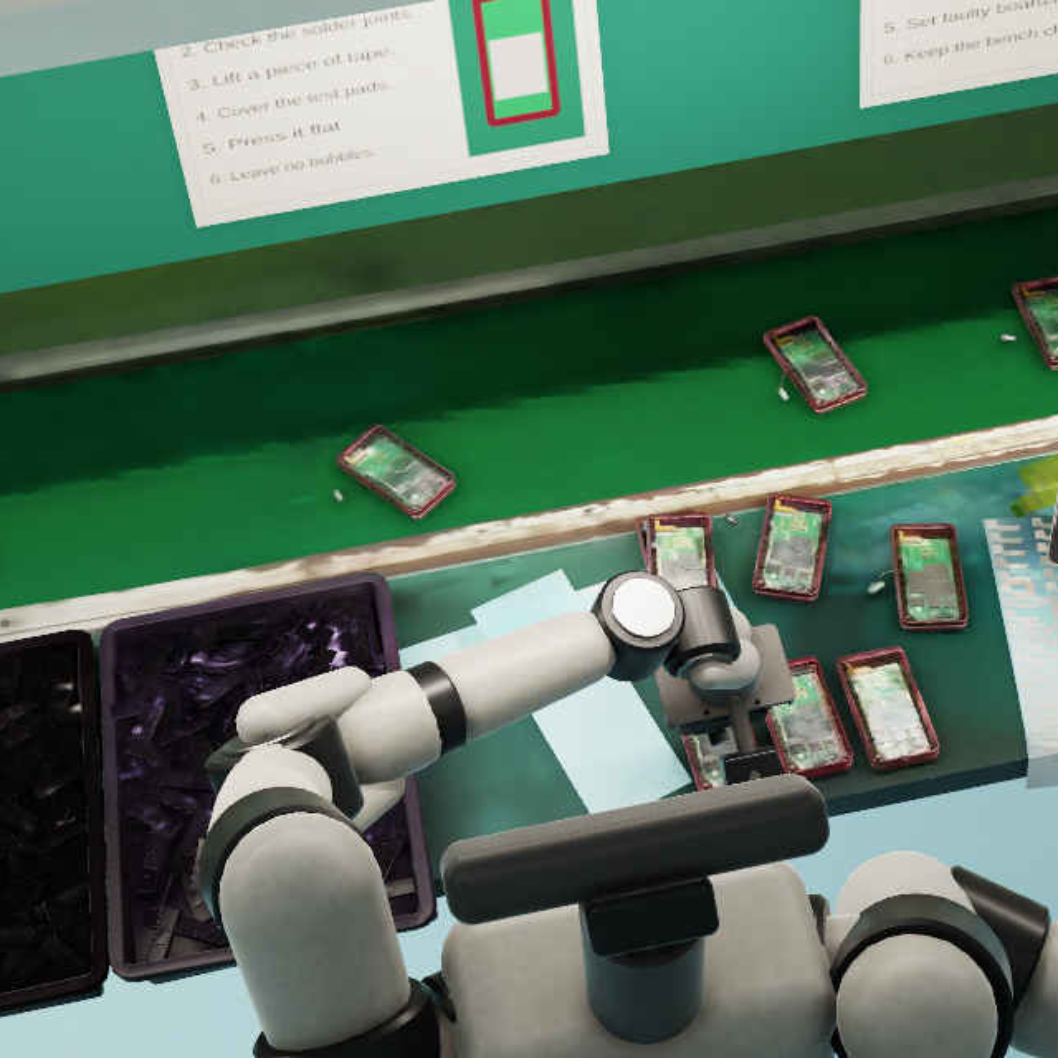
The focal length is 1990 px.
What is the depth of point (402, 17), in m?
1.32
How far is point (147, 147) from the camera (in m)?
1.35
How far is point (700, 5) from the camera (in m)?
1.36
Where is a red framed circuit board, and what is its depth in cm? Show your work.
Position in the image: (794, 564)
Edges: (760, 543), (824, 552)
Size in pixels = sqrt((824 - 760)^2 + (552 - 543)^2) = 65 px
Real size: about 5.7 cm
Distance from the camera = focal length * real size / size in pixels = 1990 * 5.7 / 65 = 174.5 cm
